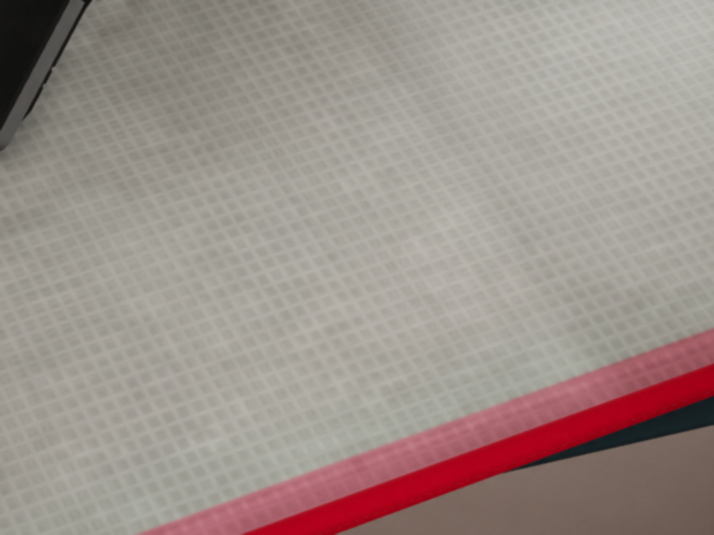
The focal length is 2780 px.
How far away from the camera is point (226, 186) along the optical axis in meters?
0.575

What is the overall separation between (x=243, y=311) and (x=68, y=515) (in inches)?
2.39

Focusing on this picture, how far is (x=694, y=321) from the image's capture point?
55.0cm

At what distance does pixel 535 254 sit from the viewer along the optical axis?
1.845ft

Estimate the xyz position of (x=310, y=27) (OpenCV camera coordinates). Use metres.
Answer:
(-0.010, -0.053, 0.611)

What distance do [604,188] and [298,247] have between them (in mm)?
66

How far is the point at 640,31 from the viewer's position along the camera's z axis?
612 millimetres

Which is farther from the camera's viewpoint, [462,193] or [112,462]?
[462,193]

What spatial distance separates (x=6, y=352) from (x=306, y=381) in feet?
0.194

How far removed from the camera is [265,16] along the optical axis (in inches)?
24.17

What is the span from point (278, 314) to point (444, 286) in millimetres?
34

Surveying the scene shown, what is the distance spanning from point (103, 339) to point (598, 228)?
0.104 meters

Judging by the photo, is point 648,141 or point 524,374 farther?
point 648,141

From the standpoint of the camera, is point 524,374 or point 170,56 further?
point 170,56

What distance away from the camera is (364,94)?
1.955ft

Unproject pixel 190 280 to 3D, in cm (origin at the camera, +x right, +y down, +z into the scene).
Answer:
(-3.3, 0.3, 55.6)

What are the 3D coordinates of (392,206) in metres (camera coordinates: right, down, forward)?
(0.007, -0.013, 0.572)

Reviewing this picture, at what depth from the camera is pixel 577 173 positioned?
1.900ft

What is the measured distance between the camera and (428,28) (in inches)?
24.08

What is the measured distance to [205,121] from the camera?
589 millimetres

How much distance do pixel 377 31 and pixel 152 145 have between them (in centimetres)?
6.1
